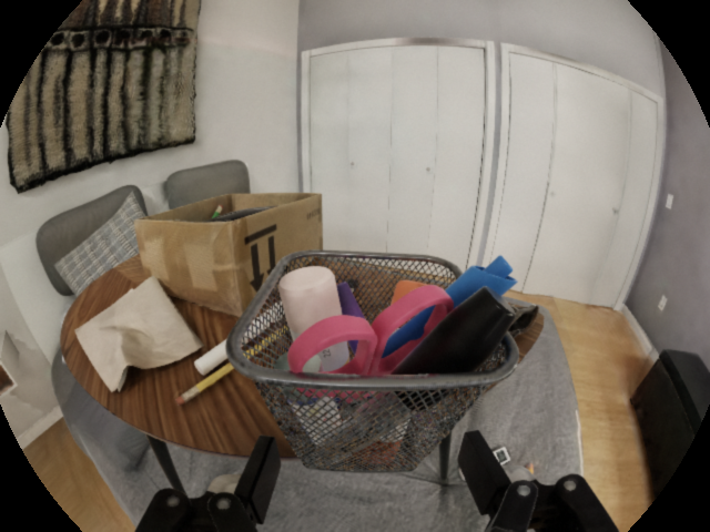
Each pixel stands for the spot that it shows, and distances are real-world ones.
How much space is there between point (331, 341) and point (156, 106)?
170.0cm

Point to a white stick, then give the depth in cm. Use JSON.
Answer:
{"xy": [215, 355], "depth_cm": 19.3}

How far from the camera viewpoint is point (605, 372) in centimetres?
105.1

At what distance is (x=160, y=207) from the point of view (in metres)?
1.132

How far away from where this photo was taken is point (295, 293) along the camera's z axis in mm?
114

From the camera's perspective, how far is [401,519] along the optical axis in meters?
0.361

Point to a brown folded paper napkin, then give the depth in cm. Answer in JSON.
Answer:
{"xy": [142, 324], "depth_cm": 21.8}

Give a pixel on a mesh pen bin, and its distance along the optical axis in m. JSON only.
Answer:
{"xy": [280, 380], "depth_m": 0.063}

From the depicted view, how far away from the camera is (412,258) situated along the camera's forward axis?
0.149 metres

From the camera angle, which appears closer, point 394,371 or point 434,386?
point 434,386

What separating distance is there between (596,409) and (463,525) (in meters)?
1.248

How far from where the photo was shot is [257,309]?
0.095 metres

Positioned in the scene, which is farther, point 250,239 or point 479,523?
point 479,523

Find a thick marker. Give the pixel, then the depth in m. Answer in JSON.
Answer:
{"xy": [484, 331], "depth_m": 0.070}

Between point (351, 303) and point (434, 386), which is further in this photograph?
point (351, 303)

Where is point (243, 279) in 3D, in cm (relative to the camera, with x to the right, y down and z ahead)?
(-11.7, 1.5, 25.8)

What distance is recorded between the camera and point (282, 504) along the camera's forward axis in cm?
37.8

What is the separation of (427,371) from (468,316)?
0.022 m

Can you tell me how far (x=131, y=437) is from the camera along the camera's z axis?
0.412 metres

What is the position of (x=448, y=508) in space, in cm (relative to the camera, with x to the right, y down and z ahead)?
(20.9, 54.0, 38.0)

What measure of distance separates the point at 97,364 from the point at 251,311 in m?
0.245
